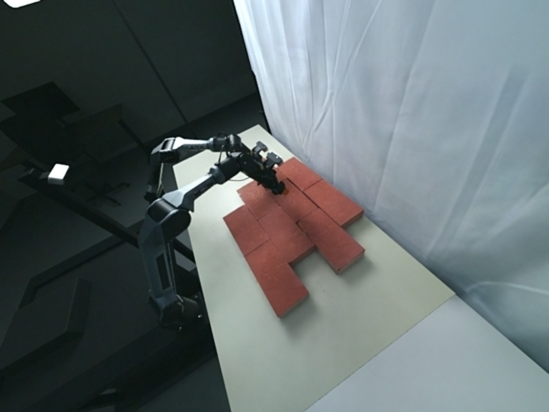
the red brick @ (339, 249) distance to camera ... 25.3 inches
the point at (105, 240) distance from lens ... 39.1 inches
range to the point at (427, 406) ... 16.8 inches
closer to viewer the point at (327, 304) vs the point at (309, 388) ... the point at (309, 388)
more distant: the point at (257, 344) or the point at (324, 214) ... the point at (324, 214)
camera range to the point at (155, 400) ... 44.8 inches
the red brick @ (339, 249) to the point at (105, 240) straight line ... 46.4 inches
